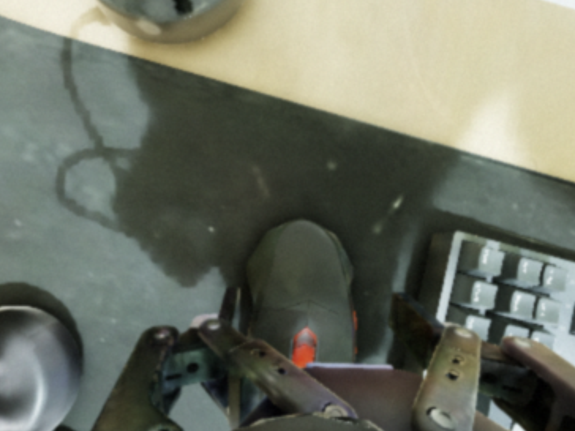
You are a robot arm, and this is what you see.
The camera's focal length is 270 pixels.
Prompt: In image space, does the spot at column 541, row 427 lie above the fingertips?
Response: No.

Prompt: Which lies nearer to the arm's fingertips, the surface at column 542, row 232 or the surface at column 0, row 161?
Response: The surface at column 542, row 232.

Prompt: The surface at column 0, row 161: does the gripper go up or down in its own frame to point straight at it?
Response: Up.

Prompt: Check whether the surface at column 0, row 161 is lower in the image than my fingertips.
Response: No.

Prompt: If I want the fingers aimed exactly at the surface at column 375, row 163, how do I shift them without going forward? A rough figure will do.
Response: Right 2 inches and up 3 inches.

